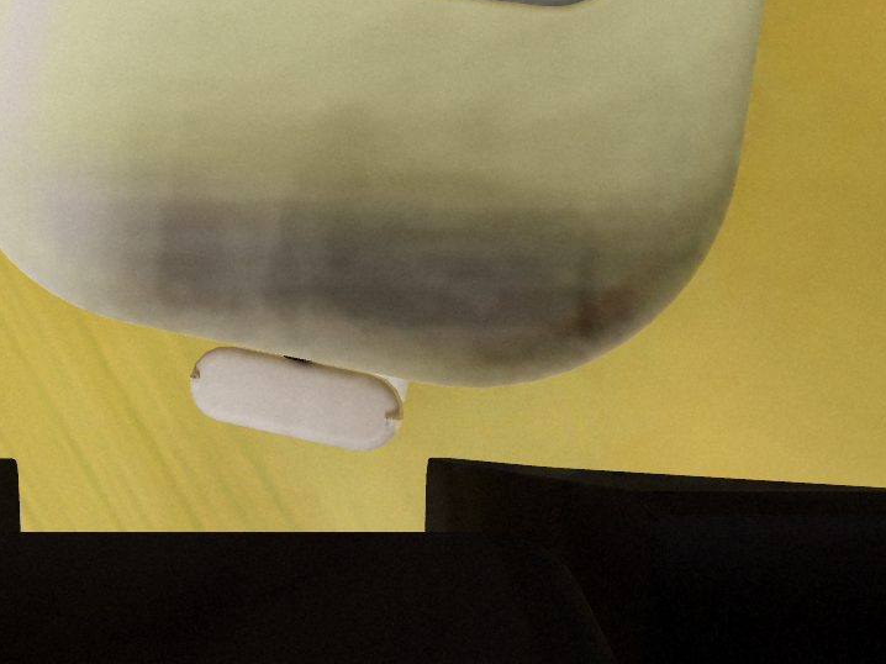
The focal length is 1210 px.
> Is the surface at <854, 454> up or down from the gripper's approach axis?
down
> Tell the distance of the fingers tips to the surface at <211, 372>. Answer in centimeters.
approximately 7.8 centimeters
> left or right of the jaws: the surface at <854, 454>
right
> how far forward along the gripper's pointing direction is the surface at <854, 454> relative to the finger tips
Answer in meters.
approximately 0.161 meters
